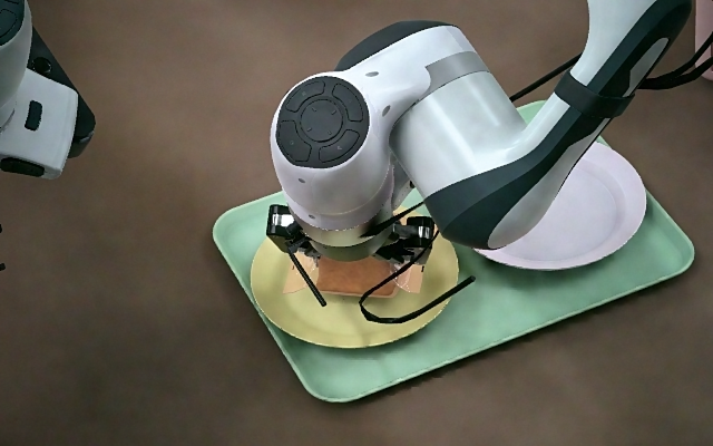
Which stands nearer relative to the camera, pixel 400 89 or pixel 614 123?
pixel 400 89

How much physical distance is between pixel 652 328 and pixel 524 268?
0.407 ft

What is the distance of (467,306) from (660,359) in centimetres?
17.7

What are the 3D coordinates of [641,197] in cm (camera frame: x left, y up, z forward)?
(-26.0, 2.3, 194.8)

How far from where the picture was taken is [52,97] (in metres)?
1.470

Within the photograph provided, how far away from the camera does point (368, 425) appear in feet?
5.894

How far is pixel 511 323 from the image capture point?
187.0 centimetres

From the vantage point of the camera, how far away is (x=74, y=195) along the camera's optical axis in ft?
6.638

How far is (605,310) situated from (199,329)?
1.174 feet

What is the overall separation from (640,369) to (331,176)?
41.3cm

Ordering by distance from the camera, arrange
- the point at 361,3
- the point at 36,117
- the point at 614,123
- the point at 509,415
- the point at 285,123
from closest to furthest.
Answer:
the point at 36,117, the point at 285,123, the point at 509,415, the point at 614,123, the point at 361,3

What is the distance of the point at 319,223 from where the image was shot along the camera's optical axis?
164.8 centimetres

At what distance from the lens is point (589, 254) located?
1906 millimetres

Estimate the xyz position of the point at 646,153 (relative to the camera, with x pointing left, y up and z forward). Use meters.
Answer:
(-0.275, 0.066, 2.025)

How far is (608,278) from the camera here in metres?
1.904

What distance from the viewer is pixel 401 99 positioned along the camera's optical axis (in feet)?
5.135

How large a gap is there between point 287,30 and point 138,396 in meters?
0.509

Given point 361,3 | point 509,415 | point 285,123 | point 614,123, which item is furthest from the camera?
point 361,3

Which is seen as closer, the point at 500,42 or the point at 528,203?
the point at 528,203

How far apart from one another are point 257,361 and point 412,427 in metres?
0.156

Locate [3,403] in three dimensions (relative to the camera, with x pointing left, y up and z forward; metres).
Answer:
(0.303, -0.155, 1.836)

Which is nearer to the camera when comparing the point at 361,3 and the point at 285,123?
the point at 285,123

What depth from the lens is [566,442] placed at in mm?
1772
